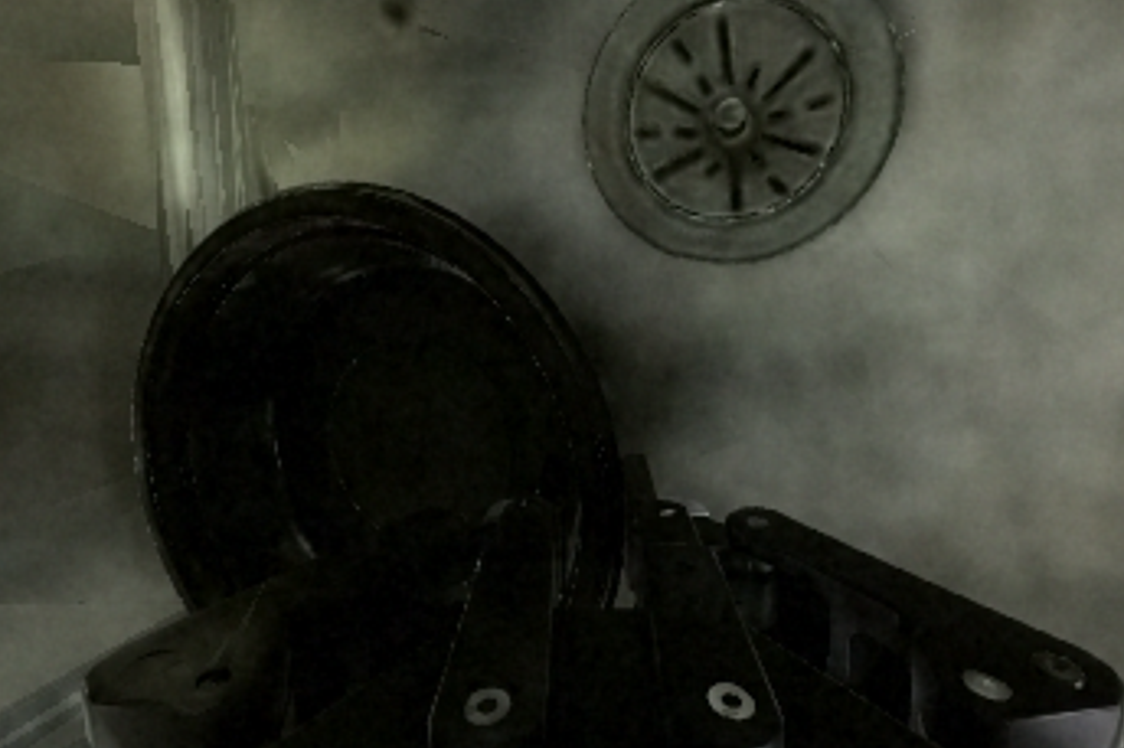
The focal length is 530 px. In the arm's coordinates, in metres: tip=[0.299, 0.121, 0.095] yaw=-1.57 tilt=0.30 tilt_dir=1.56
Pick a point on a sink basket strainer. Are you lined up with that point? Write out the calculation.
Sink basket strainer: pixel (772, 76)
Where the gripper would land: (639, 431)
Error right in the image ≈ 0.049 m
Error up in the image ≈ 0.141 m
Image right, in the arm's axes = (cos(yaw), sin(yaw)) = (cos(-1.57), sin(-1.57)) = (0.001, -1.000)
Image up, in the arm's axes = (-sin(yaw), cos(yaw)) = (1.000, 0.001)
Move = error right · image right + error up · image up = 0.049 · (0.001, -1.000) + 0.141 · (1.000, 0.001) = (0.141, -0.049) m
Goal = tip + move = (0.299, 0.121) + (0.141, -0.049) = (0.440, 0.072) m
Distance to move = √(0.141² + (-0.049)²) = 0.149 m
Lined up (within 0.02 m)? 0.149 ≥ 0.02, so no
